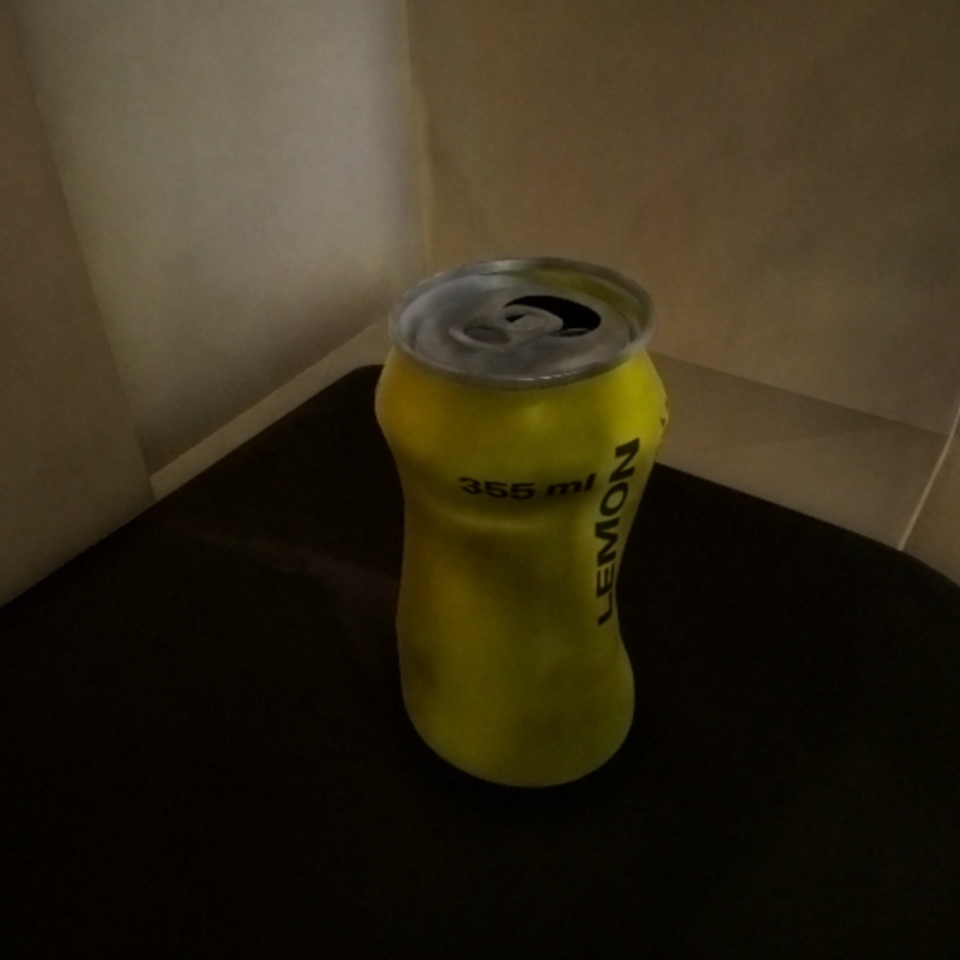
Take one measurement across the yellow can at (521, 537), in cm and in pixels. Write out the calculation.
Real size ≈ 12.6 cm
Opposite edges: (521, 256), (521, 786)
Apparent size = 786 - 256 = 530 px
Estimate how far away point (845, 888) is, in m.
0.230
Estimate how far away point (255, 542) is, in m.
0.326
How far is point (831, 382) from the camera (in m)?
0.382
